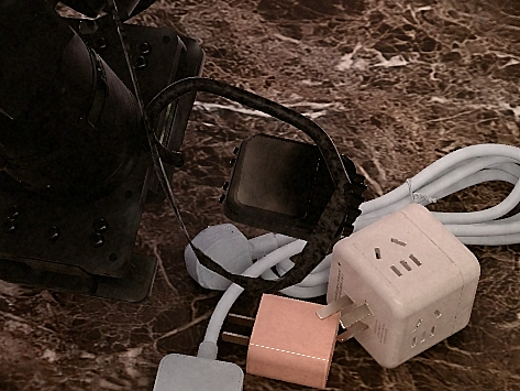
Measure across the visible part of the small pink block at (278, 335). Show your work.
Physical size ≈ 4.4 cm
Edges: (270, 378), (287, 297)
Apparent size = √((287 − 270)² + (378 − 297)²) = 83 px
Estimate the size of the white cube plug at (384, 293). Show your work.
Physical size ≈ 7.6 cm
Edges: (338, 320), (466, 247)
Apparent size = √((466 − 338)² + (320 − 247)²) = 147 px
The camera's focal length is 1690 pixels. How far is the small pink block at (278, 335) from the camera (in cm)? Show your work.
Depth = focal length × physical size / apparent size = 1690 × 4.4 / 83 = 89.6 cm
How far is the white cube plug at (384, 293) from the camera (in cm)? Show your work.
Depth = focal length × physical size / apparent size = 1690 × 7.6 / 147 = 87.4 cm
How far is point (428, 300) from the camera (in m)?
0.860
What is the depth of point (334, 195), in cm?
64.1
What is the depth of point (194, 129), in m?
1.013
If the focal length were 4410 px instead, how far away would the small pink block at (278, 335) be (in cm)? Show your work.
Depth = focal length × physical size / apparent size = 4410 × 4.4 / 83 = 233.8 cm
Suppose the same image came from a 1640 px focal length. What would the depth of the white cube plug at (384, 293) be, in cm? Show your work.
Depth = focal length × physical size / apparent size = 1640 × 7.6 / 147 = 84.8 cm
